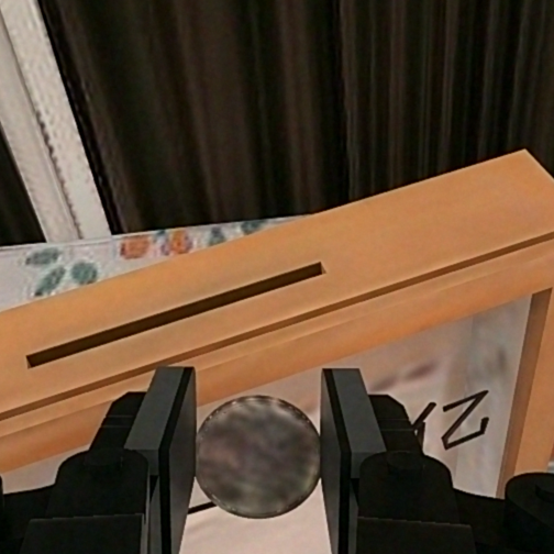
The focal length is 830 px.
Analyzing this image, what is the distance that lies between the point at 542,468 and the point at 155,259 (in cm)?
31.1

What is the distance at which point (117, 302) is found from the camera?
0.21m

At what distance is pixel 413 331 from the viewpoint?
21.2cm

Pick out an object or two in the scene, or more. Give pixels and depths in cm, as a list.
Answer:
- coin [236, 453]: 15.8 cm

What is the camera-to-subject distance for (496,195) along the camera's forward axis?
0.23 m

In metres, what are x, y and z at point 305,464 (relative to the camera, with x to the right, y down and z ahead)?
(0.005, 0.036, 0.158)

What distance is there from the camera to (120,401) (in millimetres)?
145

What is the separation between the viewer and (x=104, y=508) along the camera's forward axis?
101mm

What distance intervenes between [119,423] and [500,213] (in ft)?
0.42

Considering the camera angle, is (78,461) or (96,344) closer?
(78,461)

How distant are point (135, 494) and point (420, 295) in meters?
0.12

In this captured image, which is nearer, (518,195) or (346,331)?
(346,331)

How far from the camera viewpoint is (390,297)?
205 millimetres

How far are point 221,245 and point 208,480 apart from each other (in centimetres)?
8.0

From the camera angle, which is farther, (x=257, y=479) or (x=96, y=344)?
(x=96, y=344)

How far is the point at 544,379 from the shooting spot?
25.2cm

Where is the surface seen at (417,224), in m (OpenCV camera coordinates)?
(0.037, -0.014, 0.221)

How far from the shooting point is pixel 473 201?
0.739 ft
